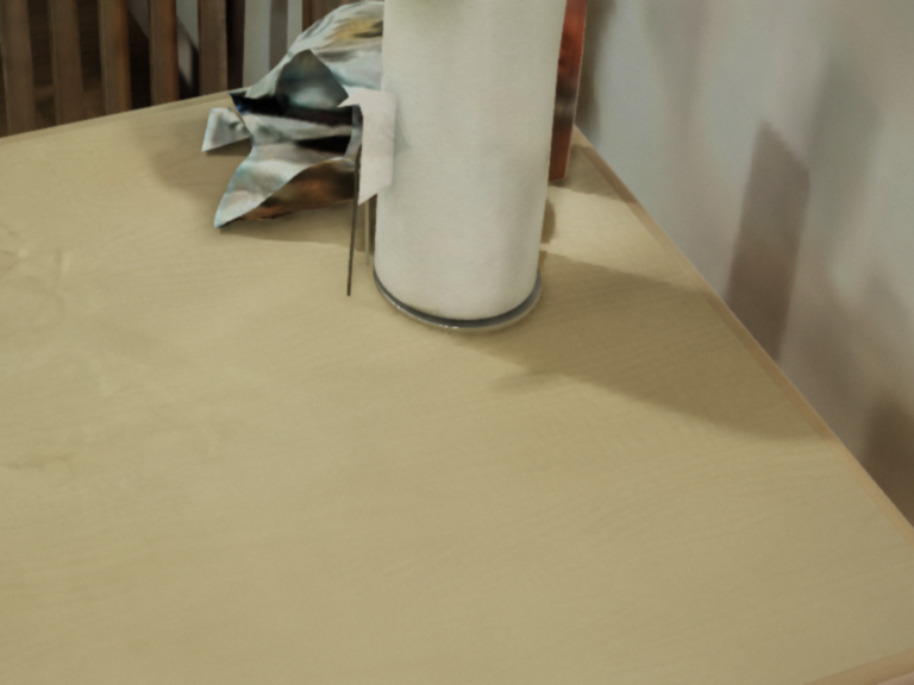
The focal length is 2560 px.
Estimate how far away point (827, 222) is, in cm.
198.6
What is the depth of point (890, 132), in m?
1.876
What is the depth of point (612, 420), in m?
1.840
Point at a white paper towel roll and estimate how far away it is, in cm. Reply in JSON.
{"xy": [452, 151], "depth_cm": 179.2}
